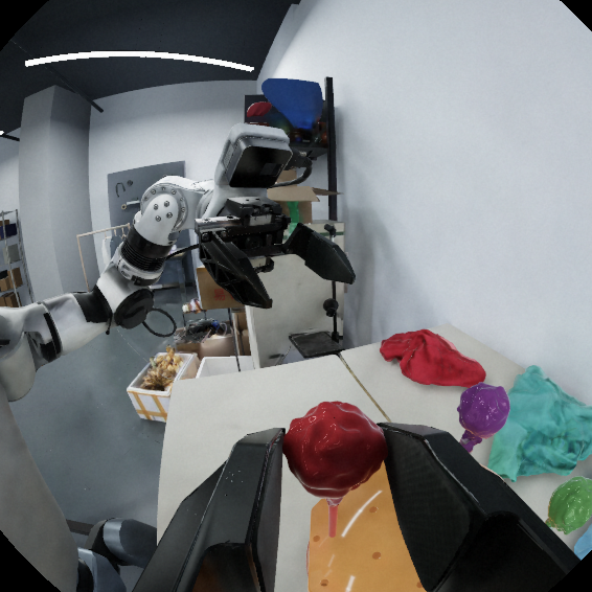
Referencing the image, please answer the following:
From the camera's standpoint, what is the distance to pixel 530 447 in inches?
9.28

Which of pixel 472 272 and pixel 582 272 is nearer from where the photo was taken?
pixel 582 272

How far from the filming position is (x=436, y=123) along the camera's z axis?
0.647 meters

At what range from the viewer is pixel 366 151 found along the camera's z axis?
3.483 feet

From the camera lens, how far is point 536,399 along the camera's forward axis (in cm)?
31.3

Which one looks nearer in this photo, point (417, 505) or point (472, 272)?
point (417, 505)

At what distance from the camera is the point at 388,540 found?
0.296 feet

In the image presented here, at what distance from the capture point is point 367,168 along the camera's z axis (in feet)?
3.564

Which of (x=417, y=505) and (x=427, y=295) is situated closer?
(x=417, y=505)

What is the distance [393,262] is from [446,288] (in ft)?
0.980

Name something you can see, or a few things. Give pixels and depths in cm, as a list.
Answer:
- red lollipop (316, 445): 5.7 cm
- teal green cloth (561, 422): 25.2 cm
- purple lollipop (491, 408): 8.7 cm
- red cloth (424, 361): 49.5 cm

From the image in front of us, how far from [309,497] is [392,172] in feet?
3.475

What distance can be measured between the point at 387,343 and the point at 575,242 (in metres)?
0.523

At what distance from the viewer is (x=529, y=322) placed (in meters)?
0.478

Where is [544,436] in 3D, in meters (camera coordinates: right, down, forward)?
(0.393, 0.229, 0.249)

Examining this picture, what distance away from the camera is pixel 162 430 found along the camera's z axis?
131.5 centimetres

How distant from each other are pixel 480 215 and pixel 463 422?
28.07 inches

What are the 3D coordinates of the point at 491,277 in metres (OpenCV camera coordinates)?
(0.531, -0.048, 0.591)
